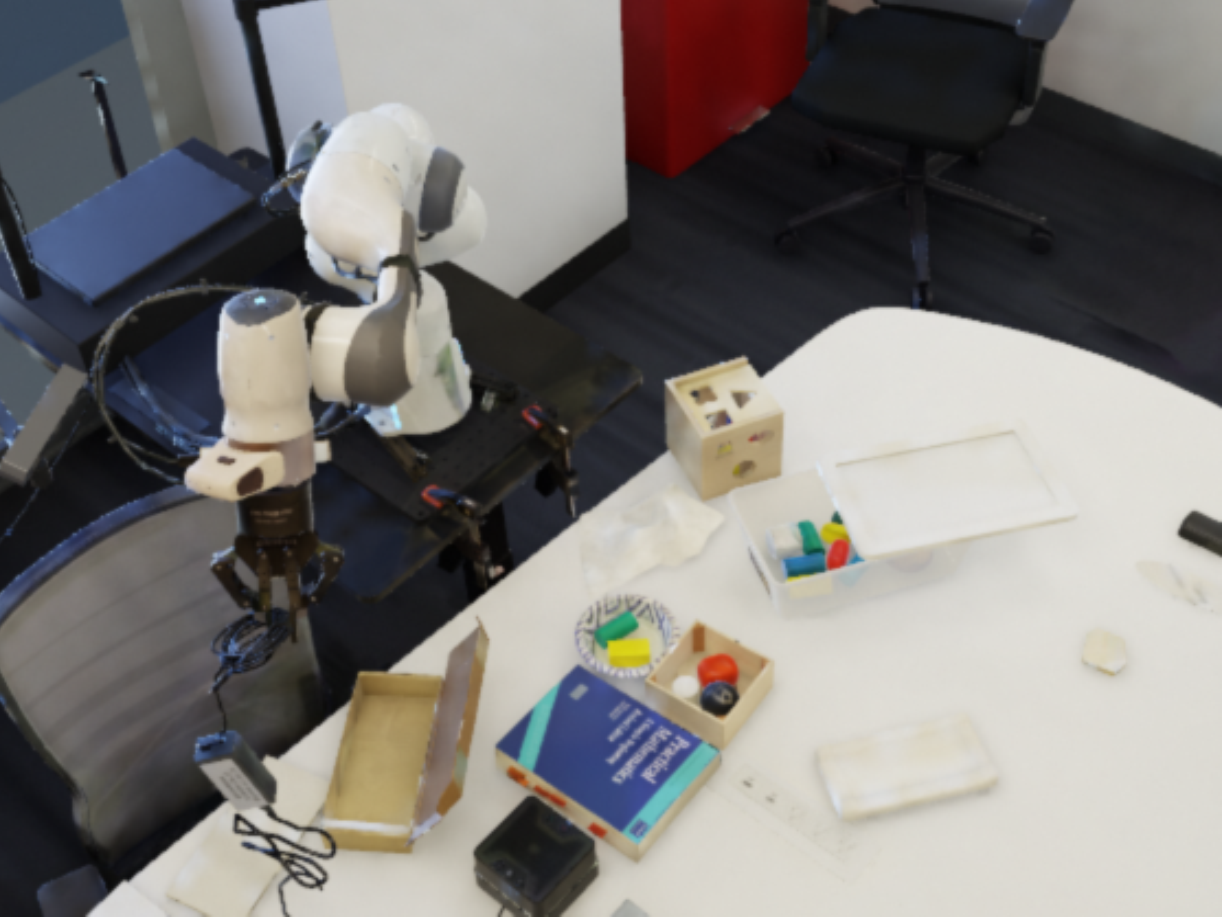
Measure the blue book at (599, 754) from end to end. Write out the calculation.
Real size ~ 25.0 cm
Opposite edges: (531, 708), (681, 809)
Apparent size = sqrt((681 - 531)**2 + (809 - 708)**2) = 181 px
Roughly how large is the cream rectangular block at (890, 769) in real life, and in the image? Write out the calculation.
Real size ~ 22.0 cm
Opposite edges: (827, 785), (983, 748)
Apparent size = sqrt((983 - 827)**2 + (785 - 748)**2) = 160 px
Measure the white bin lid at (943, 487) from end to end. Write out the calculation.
Real size ~ 33.7 cm
Opposite edges: (836, 509), (1052, 466)
Apparent size = sqrt((1052 - 836)**2 + (509 - 466)**2) = 220 px
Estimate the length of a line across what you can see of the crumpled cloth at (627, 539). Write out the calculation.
Real size ~ 21.6 cm
Opposite edges: (581, 559), (709, 506)
Apparent size = sqrt((709 - 581)**2 + (559 - 506)**2) = 139 px
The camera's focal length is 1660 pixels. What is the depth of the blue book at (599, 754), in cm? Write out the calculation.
Distance from the camera = focal length * real size / apparent size = 1660 * 25.0 / 181 = 229.3 cm
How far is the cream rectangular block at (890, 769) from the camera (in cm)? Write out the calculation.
Distance from the camera = focal length * real size / apparent size = 1660 * 22.0 / 160 = 228.2 cm
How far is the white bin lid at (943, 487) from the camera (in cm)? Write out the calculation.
Distance from the camera = focal length * real size / apparent size = 1660 * 33.7 / 220 = 254.3 cm
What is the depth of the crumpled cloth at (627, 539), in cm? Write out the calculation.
Distance from the camera = focal length * real size / apparent size = 1660 * 21.6 / 139 = 258.0 cm
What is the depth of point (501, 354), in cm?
268.5
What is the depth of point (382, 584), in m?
2.358
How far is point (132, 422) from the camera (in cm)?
264.5
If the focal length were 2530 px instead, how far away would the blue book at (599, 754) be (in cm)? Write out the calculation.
Distance from the camera = focal length * real size / apparent size = 2530 * 25.0 / 181 = 349.4 cm
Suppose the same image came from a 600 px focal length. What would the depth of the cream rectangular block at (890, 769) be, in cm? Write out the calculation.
Distance from the camera = focal length * real size / apparent size = 600 * 22.0 / 160 = 82.5 cm
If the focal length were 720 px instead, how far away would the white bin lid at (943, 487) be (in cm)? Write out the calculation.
Distance from the camera = focal length * real size / apparent size = 720 * 33.7 / 220 = 110.3 cm
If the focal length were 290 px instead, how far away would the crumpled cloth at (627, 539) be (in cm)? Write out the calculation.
Distance from the camera = focal length * real size / apparent size = 290 * 21.6 / 139 = 45.1 cm
